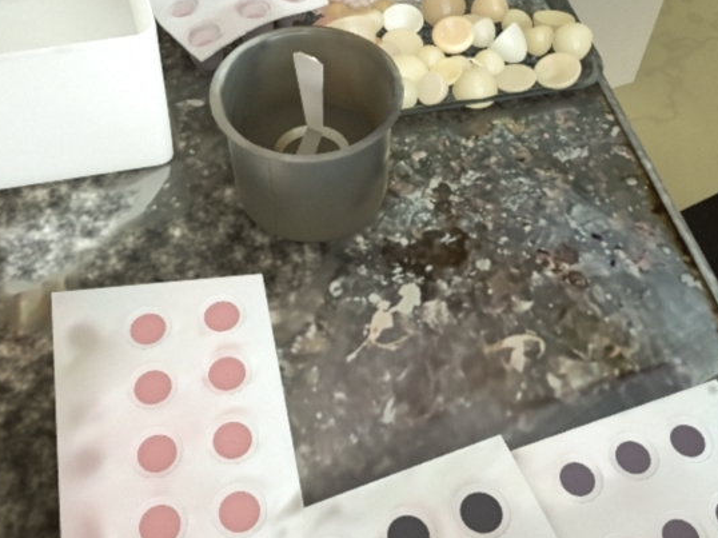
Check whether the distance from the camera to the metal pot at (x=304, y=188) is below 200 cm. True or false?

true

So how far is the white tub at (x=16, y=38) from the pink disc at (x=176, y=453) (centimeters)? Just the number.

58.7

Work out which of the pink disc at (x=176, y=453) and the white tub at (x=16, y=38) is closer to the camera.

pink disc

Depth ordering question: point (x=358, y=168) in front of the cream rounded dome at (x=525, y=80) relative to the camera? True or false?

true

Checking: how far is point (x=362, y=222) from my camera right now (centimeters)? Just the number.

80.1

